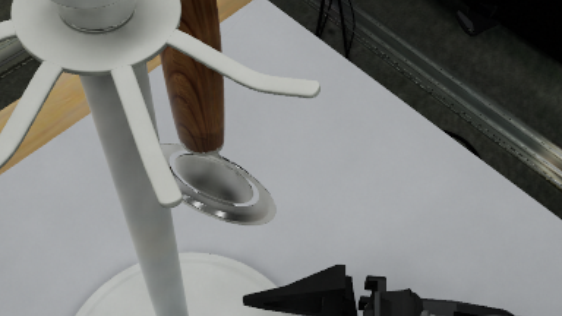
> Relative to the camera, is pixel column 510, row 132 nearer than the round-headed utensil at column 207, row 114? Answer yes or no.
no
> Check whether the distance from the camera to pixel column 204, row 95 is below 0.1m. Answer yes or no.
no
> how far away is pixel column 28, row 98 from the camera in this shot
The camera sees pixel column 28, row 98 at a depth of 14.4cm.
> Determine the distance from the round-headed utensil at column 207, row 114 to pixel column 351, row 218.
The round-headed utensil at column 207, row 114 and pixel column 351, row 218 are 36.9cm apart.
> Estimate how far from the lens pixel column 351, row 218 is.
From the lens, pixel column 351, row 218 is about 59.5cm away.
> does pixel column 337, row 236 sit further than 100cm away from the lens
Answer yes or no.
no
